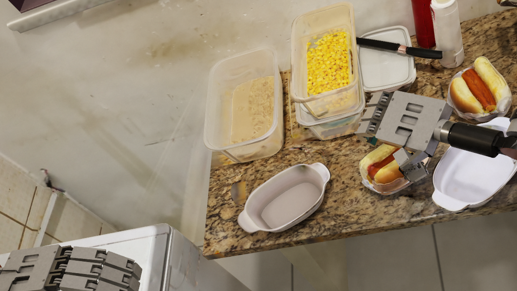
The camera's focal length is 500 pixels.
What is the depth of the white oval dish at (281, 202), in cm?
115.2
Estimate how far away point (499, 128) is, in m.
1.05
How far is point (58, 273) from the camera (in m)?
0.93
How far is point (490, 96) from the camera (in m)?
1.09
